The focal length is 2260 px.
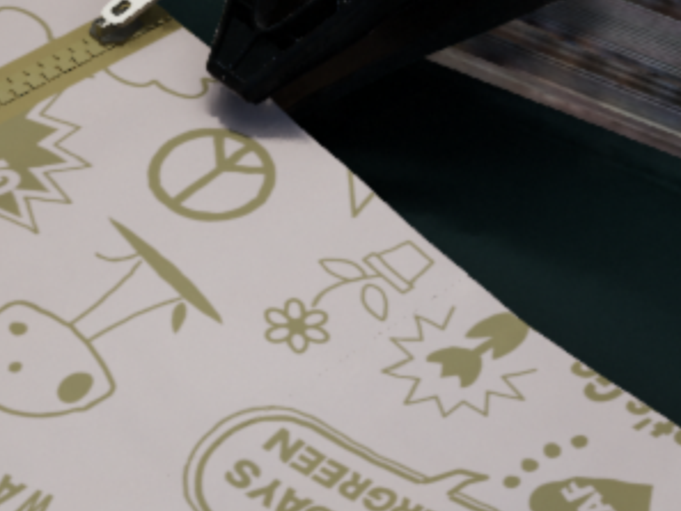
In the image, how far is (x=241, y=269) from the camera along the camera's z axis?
0.477m

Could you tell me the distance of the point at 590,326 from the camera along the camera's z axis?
0.490 metres

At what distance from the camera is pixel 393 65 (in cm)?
51.8

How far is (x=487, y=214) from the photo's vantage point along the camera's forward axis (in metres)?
0.511

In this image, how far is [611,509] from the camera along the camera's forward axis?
43.6 centimetres

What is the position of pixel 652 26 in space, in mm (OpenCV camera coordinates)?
(78, -58, 564)

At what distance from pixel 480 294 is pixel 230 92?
0.256ft

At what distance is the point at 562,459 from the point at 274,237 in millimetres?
82

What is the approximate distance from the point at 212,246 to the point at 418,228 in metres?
0.051

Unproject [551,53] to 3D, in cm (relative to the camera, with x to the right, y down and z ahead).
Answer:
(5.3, -5.1, 56.5)

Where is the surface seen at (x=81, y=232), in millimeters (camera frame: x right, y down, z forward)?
(-54, -5, 480)

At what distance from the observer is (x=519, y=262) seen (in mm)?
501

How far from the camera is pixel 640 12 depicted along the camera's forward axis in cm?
56.7

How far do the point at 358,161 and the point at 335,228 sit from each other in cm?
3.5

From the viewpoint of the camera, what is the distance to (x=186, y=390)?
1.491 feet

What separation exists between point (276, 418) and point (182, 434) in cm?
1.9

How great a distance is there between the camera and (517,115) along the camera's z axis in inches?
21.03

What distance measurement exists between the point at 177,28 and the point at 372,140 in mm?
52
